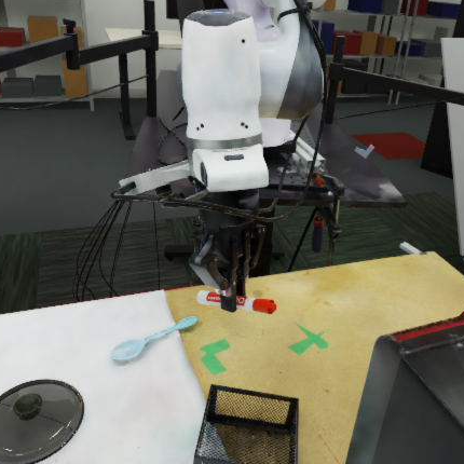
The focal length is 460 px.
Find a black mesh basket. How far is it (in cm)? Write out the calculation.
Location: (231, 420)
Opposite edges: (202, 424), (298, 426)
Span in the image = sqrt((298 - 202)^2 + (426 - 424)^2) = 96 px
True span: about 11.6 cm
Distance from the camera = focal length * true span / span in the image = 460 * 11.6 / 96 = 55.6 cm
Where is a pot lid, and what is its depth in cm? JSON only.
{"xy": [36, 428], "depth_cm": 54.7}
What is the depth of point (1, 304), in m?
1.82
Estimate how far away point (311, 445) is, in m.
0.58
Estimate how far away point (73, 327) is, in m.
0.73
